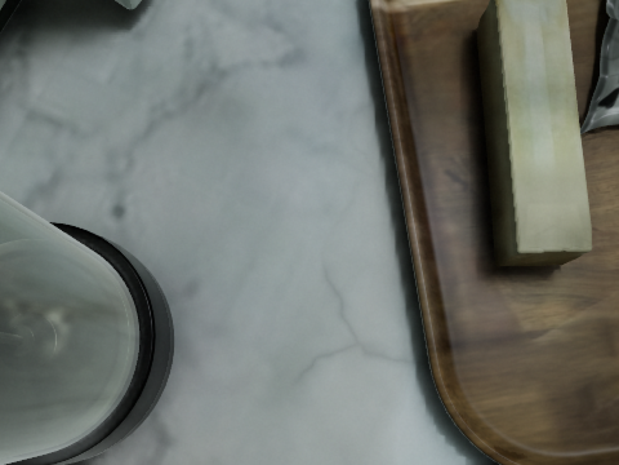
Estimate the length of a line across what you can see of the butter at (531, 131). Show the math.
Physical span ≈ 4.3 cm
Edges: (486, 135), (580, 128)
Span in pixels = sqrt((580 - 486)^2 + (135 - 128)^2) = 94 px
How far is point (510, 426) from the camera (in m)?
0.308
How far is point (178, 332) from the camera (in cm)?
33.1
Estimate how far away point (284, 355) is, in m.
0.328
